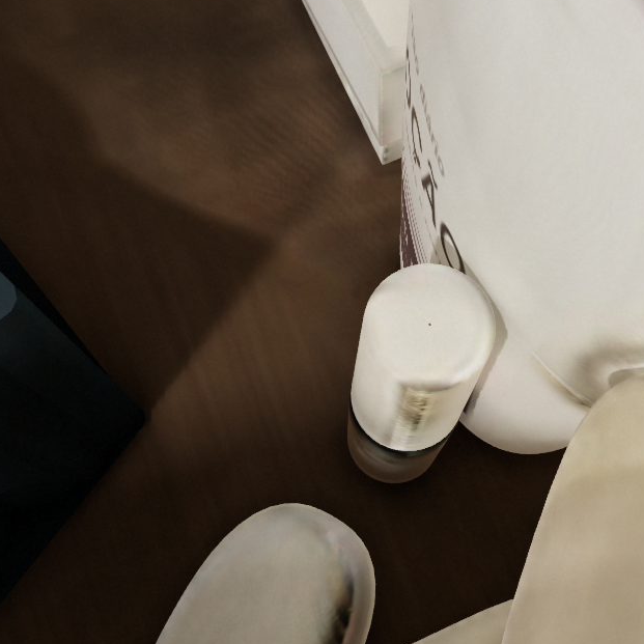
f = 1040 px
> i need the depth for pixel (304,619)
Approximately 17.3 cm
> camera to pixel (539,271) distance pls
Approximately 11.2 cm
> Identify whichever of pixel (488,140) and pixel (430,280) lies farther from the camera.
Pixel (430,280)
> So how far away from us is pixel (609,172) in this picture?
Approximately 9.1 cm
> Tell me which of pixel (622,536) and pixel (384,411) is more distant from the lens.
Pixel (384,411)
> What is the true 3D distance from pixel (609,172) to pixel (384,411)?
Approximately 6.6 cm
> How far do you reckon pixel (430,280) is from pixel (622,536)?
Approximately 4.9 cm
